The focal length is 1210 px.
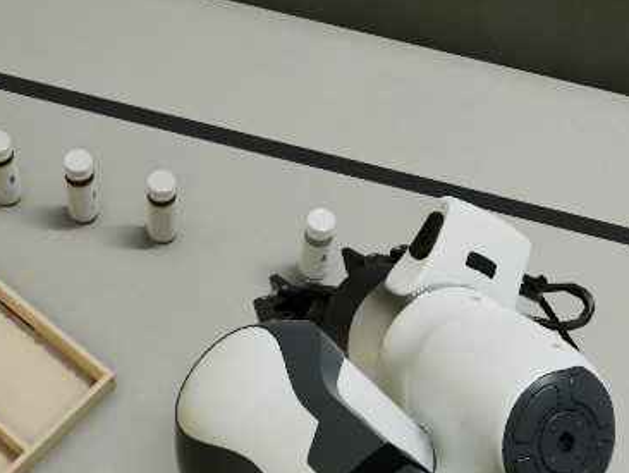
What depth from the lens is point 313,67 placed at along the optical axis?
1164mm

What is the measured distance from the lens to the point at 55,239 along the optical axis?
1.032 metres

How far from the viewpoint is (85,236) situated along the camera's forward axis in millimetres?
1037

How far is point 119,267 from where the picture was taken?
1.023 metres

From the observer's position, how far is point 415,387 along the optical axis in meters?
0.639

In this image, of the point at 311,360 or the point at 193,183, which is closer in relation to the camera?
the point at 311,360

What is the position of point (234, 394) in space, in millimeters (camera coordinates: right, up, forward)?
(-38, -75, 573)

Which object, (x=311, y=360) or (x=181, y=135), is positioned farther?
(x=181, y=135)

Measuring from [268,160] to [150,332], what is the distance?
0.670ft

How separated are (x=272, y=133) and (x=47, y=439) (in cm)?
36.2

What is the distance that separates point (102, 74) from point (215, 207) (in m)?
0.183

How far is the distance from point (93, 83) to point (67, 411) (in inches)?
13.71

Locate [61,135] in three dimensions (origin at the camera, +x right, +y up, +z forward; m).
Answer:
(-0.228, 0.091, 1.094)

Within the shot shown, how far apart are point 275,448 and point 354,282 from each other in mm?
240

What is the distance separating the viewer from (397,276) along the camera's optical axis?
712mm

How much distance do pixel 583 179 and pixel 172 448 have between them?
45.4 centimetres

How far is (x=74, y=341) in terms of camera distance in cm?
95.1

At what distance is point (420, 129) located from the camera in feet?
3.719

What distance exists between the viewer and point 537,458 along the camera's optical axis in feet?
1.886

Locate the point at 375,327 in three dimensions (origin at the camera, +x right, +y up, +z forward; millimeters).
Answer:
(35, -52, 696)
